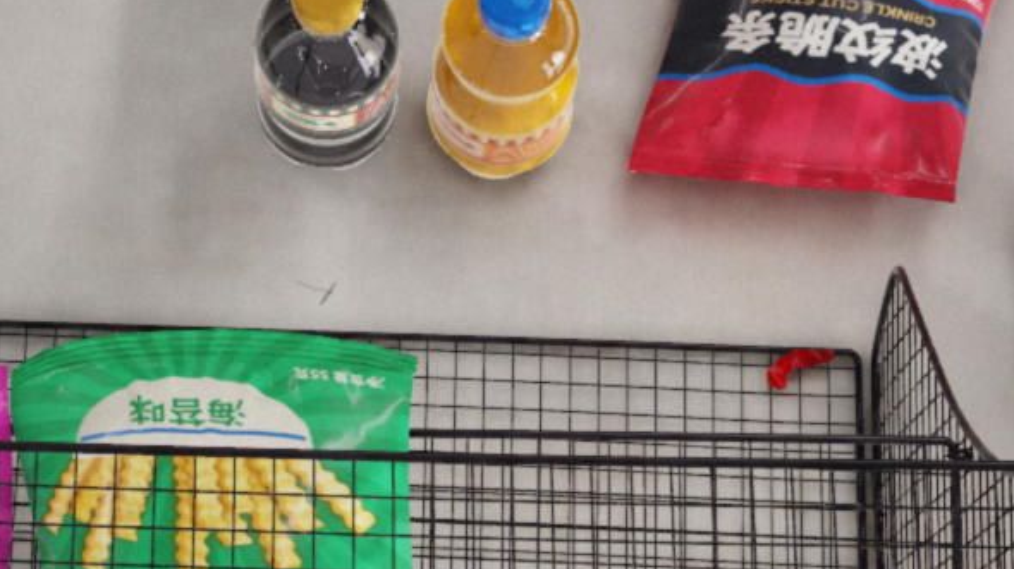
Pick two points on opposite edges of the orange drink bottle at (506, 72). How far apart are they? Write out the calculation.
Real size ≈ 6.1 cm
Edge pixels: (433, 61), (575, 83)
Apparent size = sqrt((575 - 433)^2 + (83 - 61)^2) = 144 px
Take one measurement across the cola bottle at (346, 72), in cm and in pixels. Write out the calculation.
Real size ≈ 6.1 cm
Edge pixels: (254, 72), (400, 72)
Apparent size = 400 - 254 = 146 px
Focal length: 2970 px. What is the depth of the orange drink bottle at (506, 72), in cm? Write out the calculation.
Distance = focal length * real size / apparent size = 2970 * 6.1 / 144 = 125.8 cm
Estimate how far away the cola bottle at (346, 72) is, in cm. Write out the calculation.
Distance = focal length * real size / apparent size = 2970 * 6.1 / 146 = 124.1 cm
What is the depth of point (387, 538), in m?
1.036
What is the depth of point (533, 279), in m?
1.312
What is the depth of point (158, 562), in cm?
101.6
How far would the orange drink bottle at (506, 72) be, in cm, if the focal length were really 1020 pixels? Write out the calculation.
Distance = focal length * real size / apparent size = 1020 * 6.1 / 144 = 43.2 cm
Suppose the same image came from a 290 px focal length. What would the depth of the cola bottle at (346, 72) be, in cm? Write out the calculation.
Distance = focal length * real size / apparent size = 290 * 6.1 / 146 = 12.1 cm
